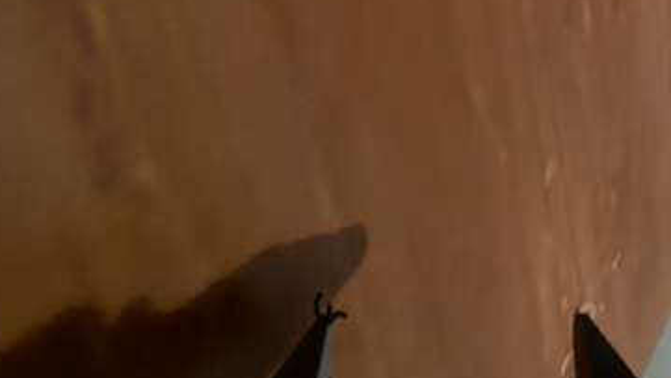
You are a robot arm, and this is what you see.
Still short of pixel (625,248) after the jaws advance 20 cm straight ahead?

Nope

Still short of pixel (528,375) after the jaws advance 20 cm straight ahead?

Nope

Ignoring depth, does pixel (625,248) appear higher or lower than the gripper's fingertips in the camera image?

Higher

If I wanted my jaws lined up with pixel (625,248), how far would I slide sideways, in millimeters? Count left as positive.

-55

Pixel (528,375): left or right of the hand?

right

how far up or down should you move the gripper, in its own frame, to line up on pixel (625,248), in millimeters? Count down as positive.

68

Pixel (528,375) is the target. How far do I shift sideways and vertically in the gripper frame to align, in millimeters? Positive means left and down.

-21, 69

